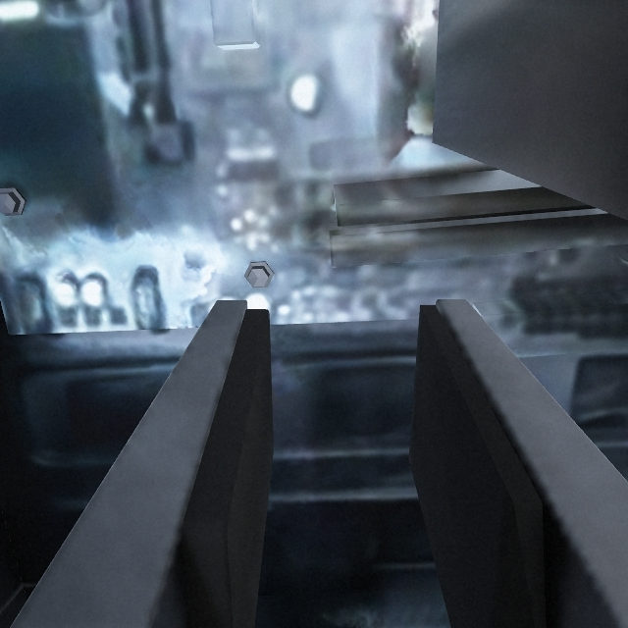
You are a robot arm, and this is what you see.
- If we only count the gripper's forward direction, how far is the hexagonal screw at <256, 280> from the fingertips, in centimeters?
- 6.5 centimeters
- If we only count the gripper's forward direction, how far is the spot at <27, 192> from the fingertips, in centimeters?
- 7.0 centimeters
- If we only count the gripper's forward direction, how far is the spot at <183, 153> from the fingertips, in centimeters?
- 6.9 centimeters
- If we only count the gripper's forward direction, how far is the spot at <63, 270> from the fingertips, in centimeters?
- 6.9 centimeters
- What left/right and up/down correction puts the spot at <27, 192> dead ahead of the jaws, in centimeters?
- 7.3 centimeters left; 1.4 centimeters up
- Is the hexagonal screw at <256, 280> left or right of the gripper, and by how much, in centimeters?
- 1.8 centimeters left
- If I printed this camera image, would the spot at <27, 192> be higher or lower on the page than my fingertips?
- higher
